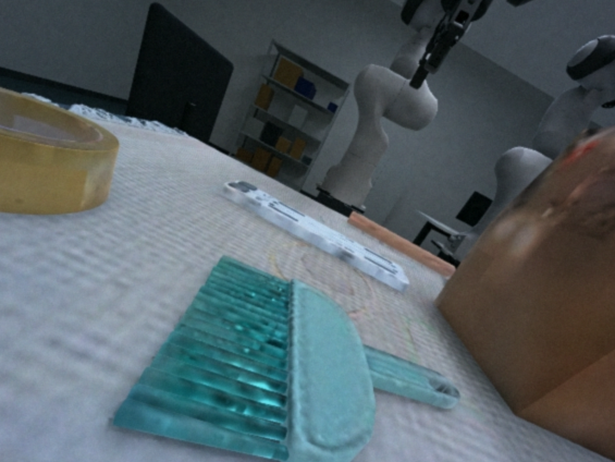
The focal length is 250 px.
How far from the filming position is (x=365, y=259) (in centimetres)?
32.3

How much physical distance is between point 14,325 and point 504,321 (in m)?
0.342

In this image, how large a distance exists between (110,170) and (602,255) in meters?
0.379

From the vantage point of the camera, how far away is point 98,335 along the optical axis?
108mm

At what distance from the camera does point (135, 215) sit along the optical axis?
19.9 centimetres

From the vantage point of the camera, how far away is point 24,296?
107 millimetres

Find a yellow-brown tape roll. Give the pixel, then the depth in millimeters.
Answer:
(35, 167), 139 millimeters

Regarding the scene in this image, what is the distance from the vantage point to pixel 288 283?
201 millimetres

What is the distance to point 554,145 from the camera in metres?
0.733

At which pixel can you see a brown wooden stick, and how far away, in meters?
(372, 227), 0.527 meters

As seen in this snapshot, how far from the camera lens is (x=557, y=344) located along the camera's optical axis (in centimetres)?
19.3

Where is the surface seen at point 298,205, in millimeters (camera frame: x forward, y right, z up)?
(481, -16, 49)

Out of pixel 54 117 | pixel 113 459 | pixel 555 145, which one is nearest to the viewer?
pixel 113 459

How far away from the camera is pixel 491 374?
0.231m

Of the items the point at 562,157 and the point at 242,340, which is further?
the point at 562,157

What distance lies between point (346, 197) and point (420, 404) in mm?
650

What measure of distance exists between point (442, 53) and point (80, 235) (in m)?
0.491

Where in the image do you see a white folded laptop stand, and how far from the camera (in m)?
(401, 281), 0.320 m

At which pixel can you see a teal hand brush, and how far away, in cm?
[331,411], 11.6 cm

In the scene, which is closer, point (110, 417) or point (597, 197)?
point (110, 417)

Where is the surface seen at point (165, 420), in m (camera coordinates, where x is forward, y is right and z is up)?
(0.086, -0.049, -0.066)
